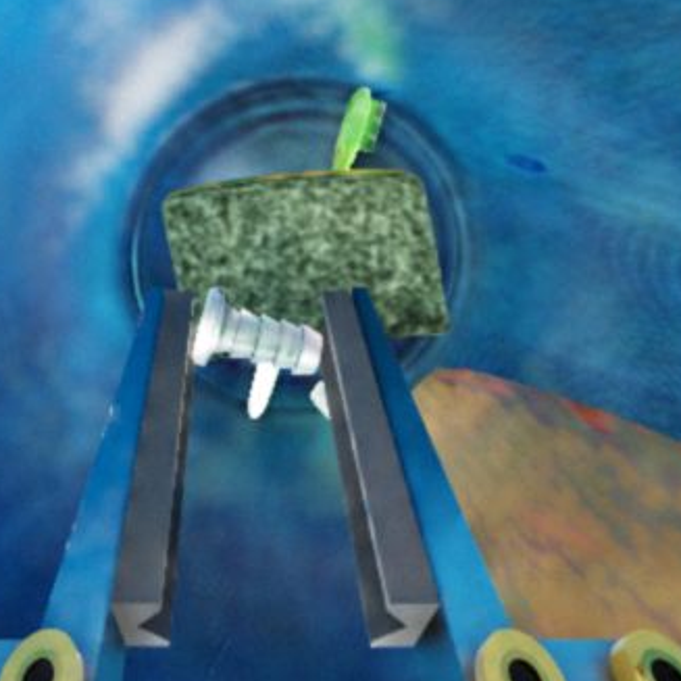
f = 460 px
Question: How far away does the spot at pixel column 488, row 146 sit from the point where this was shot?
Answer: About 21.0 cm.

Question: Give the depth of the spot at pixel column 244, row 555 relative to the camera.
Answer: About 22.1 cm.

Question: How far from the camera would you say the spot at pixel column 436, row 542 is?
Answer: That's 9.5 cm.

Question: How far back from the lens is the small metal hose fitting at column 225, row 330?
Answer: Roughly 12.7 cm from the viewpoint.

